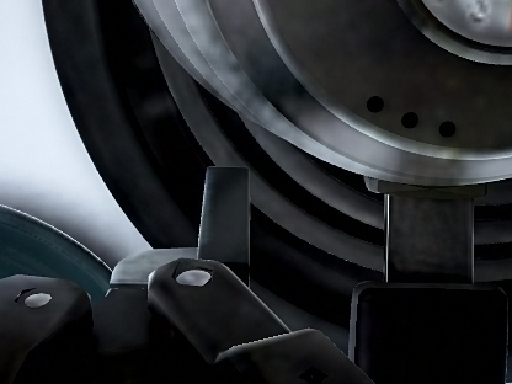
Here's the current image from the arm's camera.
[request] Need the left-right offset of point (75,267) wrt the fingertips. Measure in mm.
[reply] 79 mm to the left.
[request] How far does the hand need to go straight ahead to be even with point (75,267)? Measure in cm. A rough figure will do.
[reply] Around 9 cm.
